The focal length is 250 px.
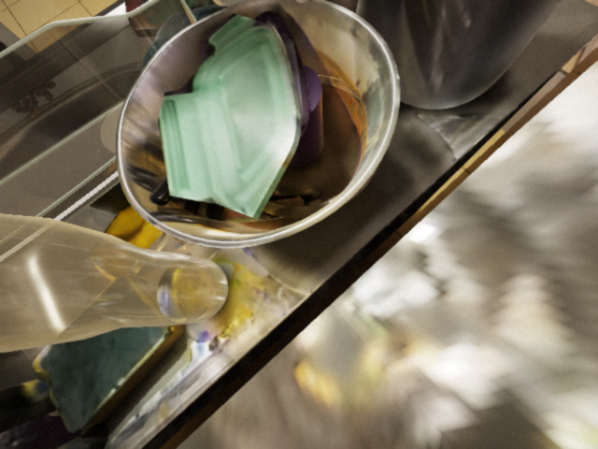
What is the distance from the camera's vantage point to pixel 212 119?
0.656 feet

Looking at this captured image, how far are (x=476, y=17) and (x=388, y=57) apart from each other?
0.073 metres

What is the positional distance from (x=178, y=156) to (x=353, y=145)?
0.570 ft

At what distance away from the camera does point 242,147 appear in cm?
18.6

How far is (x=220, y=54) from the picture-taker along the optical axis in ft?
0.724

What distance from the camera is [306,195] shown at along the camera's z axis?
0.883ft

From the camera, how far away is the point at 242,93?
0.663 ft

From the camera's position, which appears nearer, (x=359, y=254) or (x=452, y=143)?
(x=452, y=143)

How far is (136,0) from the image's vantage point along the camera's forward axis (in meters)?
0.379

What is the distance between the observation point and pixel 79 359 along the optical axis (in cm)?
22.5

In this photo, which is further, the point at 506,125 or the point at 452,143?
the point at 506,125

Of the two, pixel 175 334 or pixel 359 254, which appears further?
pixel 359 254

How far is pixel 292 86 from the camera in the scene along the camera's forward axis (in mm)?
194

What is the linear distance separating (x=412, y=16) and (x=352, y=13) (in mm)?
51

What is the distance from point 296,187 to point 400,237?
2.913 feet

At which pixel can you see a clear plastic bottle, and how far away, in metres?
[99,290], 0.113 metres

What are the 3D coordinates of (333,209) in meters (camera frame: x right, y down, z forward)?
(0.022, -0.010, 0.160)

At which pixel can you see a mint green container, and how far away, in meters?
(217, 123), 0.198 meters

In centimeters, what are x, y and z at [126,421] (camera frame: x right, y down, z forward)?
(-15.7, 17.9, 22.7)
